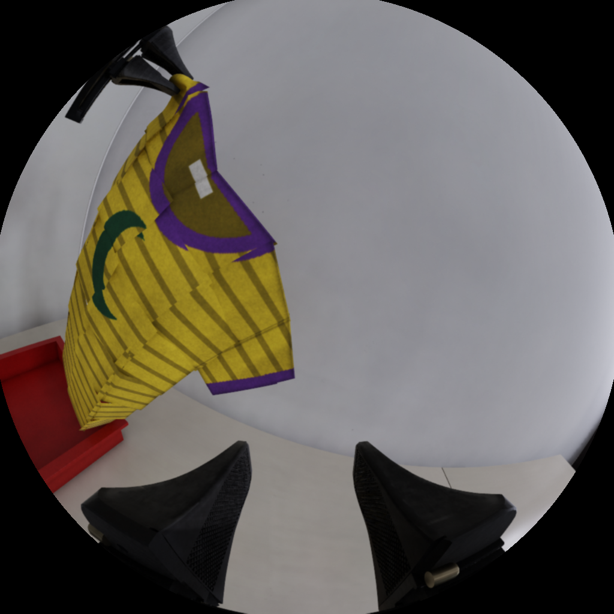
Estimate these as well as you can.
Q: Gripper needs to go left or right to reach point column 105, row 340?
Options: right | left
A: left
Q: Along the approach vector, what's the offset from the TCP to point column 289, row 517?
Options: 0.040 meters | 0.116 meters | 0.198 meters | 0.068 meters
A: 0.198 meters
Q: Would moving the gripper 0.1 meters in its pointing direction leave it still before point column 105, row 340?
Options: No | Yes
A: No
